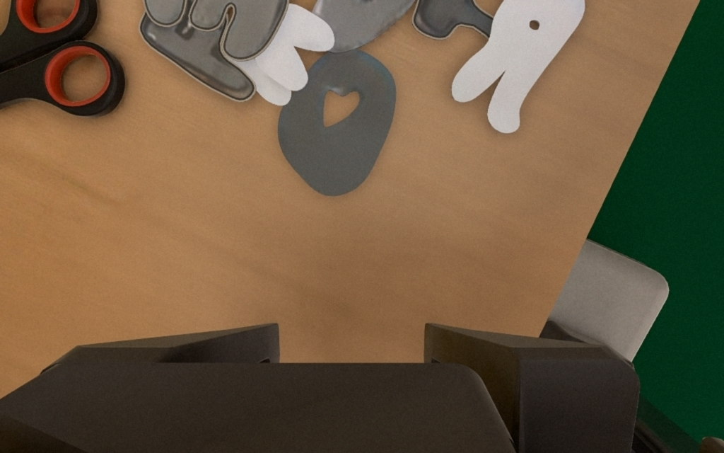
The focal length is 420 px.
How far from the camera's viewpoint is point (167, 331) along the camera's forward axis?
217 mm

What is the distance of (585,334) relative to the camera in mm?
758

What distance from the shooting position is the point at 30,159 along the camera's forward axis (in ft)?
0.68

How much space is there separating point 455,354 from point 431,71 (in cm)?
14.1

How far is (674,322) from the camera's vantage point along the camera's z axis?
94.9 cm

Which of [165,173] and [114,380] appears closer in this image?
[114,380]

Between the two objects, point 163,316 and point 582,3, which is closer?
point 582,3

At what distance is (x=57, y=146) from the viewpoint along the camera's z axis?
20.7 cm

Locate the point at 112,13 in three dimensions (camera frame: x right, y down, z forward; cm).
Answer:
(-11.9, -10.1, 19.8)

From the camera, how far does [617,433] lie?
0.07 metres

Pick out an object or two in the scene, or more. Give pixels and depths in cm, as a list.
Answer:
- grey cutout [357,148]: 20.0 cm

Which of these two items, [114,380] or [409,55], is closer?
[114,380]

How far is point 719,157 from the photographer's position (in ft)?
2.95

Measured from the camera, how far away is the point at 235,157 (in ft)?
0.67

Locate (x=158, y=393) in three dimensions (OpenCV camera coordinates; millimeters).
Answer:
(-29, 24, 60)

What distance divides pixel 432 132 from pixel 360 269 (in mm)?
76

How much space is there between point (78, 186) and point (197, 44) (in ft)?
0.31

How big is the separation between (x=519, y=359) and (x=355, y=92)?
0.16 metres
